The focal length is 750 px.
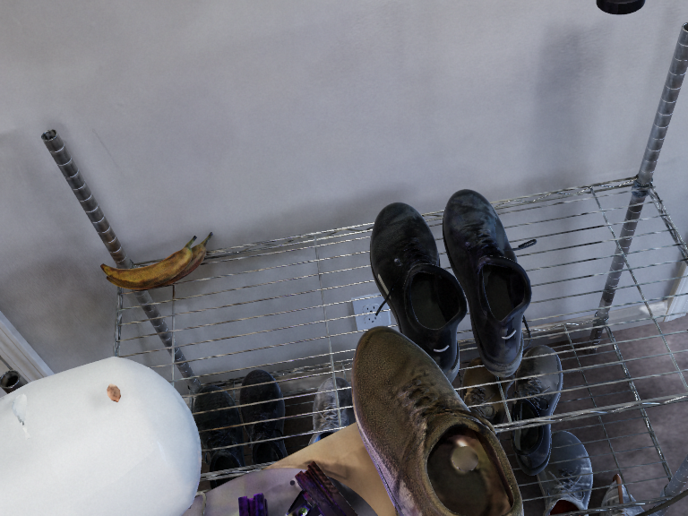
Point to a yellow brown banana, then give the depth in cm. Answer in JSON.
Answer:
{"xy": [140, 279], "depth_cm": 117.5}

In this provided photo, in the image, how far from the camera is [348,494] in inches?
29.58

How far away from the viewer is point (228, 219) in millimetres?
1259

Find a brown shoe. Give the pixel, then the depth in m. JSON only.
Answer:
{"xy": [415, 414], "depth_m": 0.714}

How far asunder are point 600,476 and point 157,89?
1.16 m

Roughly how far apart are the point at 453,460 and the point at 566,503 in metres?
0.87

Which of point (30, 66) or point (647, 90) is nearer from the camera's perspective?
point (30, 66)

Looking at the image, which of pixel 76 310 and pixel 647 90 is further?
pixel 76 310

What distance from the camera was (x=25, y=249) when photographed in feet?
4.05

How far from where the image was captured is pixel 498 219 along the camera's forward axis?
3.773 ft

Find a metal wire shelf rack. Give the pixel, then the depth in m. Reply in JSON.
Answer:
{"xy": [676, 76], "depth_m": 1.055}

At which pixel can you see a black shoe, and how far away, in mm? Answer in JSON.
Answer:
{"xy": [402, 279], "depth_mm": 1080}

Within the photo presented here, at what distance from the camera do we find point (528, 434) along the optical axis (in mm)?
1413

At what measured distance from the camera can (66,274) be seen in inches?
51.20

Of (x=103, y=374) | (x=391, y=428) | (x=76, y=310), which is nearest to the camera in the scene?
(x=103, y=374)

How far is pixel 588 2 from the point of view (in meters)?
1.03

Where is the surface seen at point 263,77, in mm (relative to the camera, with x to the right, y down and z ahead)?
(-113, -253, 1048)

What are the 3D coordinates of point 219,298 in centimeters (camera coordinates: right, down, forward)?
(-23.8, 7.8, 142.4)

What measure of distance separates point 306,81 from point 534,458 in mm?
782

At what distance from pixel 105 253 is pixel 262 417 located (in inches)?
17.33

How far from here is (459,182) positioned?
1.28 m
